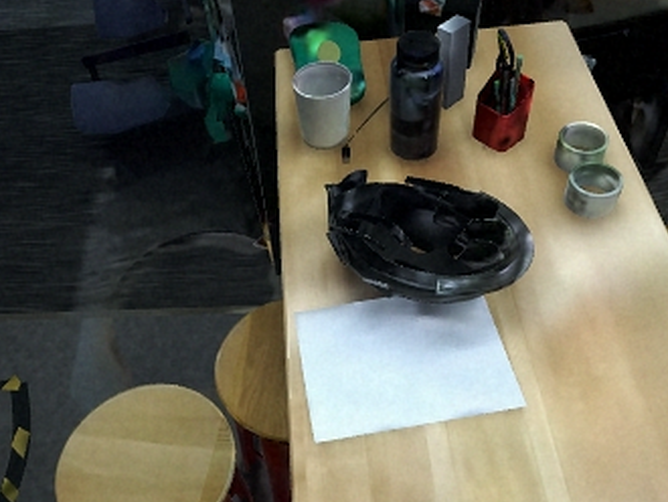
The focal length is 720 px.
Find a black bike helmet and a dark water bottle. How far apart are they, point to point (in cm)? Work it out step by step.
Black bike helmet: at (399, 209), depth ≈ 107.8 cm
Dark water bottle: at (420, 100), depth ≈ 115.9 cm
Difference across the image ≈ 18.9 cm
Depth difference = 115.9 - 107.8 = 8.1 cm
Straight-line distance = √(difference across the image² + depth difference²) = √(18.9² + 8.1²) = 20.6 cm
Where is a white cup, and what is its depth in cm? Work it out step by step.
Pixel: (328, 130)
Opposite edges: (321, 60), (321, 149)
Size in the image = 149 - 60 = 89 px
Real size ≈ 15.3 cm
Distance from the camera = focal length × real size / size in the image = 720 × 15.3 / 89 = 123.8 cm
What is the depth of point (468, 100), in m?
1.356
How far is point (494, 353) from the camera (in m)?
1.009
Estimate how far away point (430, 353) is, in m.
1.018
